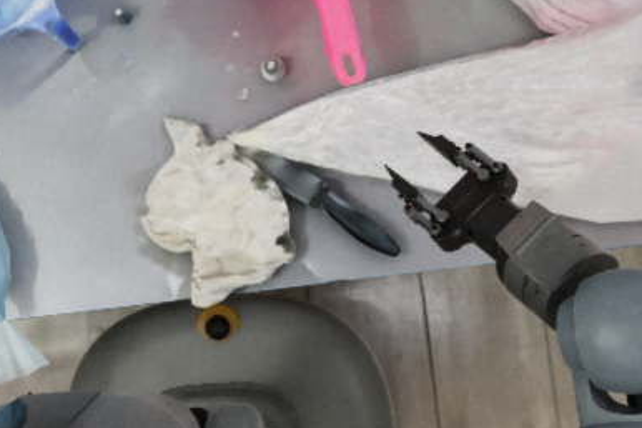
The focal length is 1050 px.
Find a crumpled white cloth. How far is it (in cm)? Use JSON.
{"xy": [240, 228], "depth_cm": 111.6}
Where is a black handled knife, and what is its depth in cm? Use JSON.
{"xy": [370, 237], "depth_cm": 110.5}
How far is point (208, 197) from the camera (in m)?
1.13
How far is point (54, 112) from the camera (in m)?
1.19
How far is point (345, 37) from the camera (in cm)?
107.0
